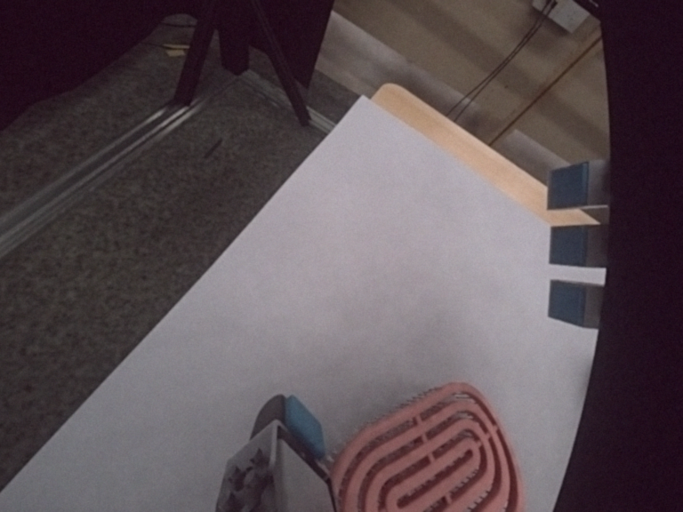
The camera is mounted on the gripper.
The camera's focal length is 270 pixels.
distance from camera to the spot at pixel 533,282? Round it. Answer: around 26cm
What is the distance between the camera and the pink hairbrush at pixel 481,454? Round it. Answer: around 15cm
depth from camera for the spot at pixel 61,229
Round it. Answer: around 76cm
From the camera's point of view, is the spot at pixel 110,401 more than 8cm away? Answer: yep
